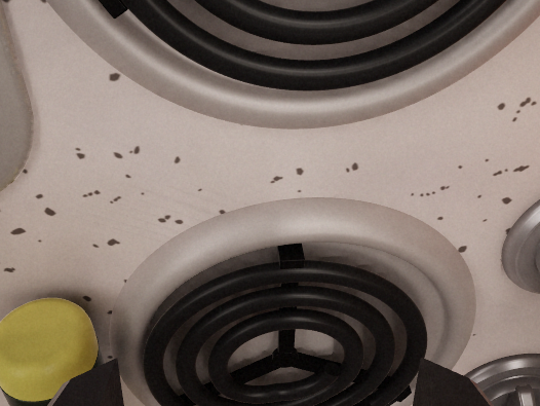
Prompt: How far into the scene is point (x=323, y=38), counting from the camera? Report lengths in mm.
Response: 127

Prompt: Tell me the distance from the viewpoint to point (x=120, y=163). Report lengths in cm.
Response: 16.0

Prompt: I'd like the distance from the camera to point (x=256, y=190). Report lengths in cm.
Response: 17.1

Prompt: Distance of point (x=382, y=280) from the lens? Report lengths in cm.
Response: 18.5

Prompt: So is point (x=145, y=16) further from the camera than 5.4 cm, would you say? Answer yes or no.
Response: yes

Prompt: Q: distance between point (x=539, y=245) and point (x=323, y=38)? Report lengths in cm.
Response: 11.5

